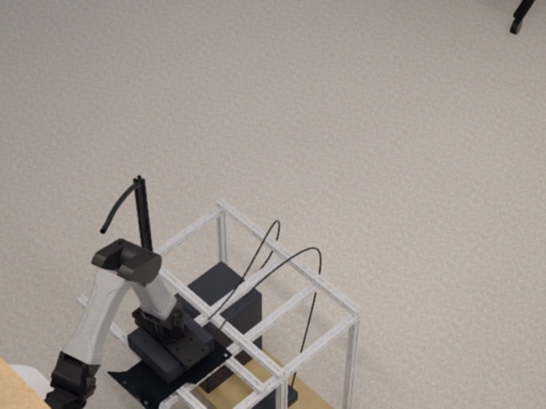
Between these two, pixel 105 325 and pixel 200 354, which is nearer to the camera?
pixel 105 325

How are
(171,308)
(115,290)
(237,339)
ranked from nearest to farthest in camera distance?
(115,290)
(171,308)
(237,339)

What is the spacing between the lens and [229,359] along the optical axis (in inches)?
109.06

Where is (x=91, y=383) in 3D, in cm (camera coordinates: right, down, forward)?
(-35.1, 34.8, 233.8)

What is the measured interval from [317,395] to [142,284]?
3.264 feet

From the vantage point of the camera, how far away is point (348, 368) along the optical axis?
3.050 meters

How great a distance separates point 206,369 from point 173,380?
3.15 inches

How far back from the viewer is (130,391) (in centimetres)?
270.0

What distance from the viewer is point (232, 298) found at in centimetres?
290.4

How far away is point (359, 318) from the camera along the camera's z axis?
9.462ft

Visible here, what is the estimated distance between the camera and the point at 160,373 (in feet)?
8.883

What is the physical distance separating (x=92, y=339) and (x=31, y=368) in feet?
1.499

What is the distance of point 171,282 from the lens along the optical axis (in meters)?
2.911

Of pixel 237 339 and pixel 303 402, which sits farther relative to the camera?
pixel 303 402

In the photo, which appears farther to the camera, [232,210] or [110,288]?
[232,210]

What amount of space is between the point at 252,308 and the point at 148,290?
0.727 meters

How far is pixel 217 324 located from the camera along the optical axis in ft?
9.340

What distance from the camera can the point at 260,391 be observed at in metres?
2.708

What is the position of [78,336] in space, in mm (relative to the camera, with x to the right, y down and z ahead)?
(-375, 254, 2322)

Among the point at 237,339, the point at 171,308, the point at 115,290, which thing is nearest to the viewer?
the point at 115,290

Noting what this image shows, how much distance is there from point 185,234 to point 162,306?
19.68 inches

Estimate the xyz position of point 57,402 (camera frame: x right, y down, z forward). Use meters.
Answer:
(-0.412, 0.380, 2.308)
